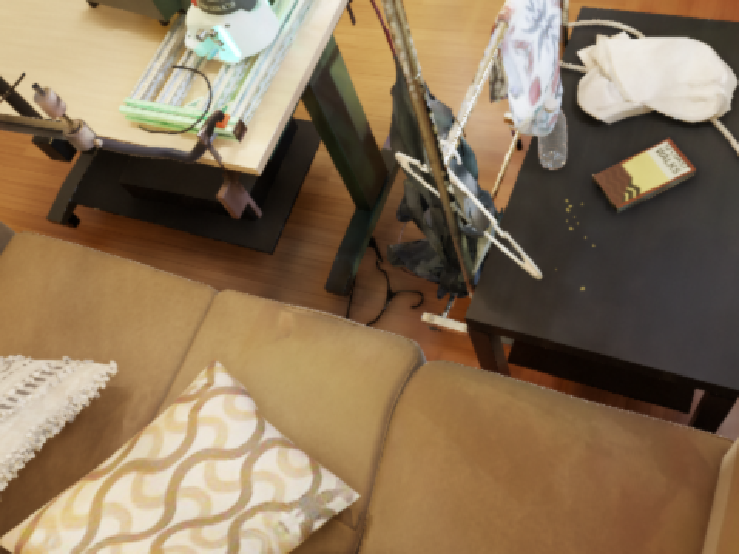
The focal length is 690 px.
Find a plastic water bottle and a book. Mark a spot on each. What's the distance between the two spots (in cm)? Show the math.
Plastic water bottle: pixel (548, 130), depth ≈ 146.7 cm
Book: pixel (637, 176), depth ≈ 151.9 cm
Offset in the image plane ≈ 22.5 cm
Depth offset = 151.9 - 146.7 = 5.2 cm
Total distance = sqrt(offset in the image plane^2 + depth offset^2) = sqrt(22.5^2 + 5.2^2) = 23.1 cm
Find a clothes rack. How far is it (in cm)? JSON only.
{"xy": [411, 67], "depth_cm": 94.0}
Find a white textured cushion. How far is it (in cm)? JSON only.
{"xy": [31, 401], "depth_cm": 146.6}
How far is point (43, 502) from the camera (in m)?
1.548
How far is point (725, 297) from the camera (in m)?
1.387
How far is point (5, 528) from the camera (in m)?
1.543
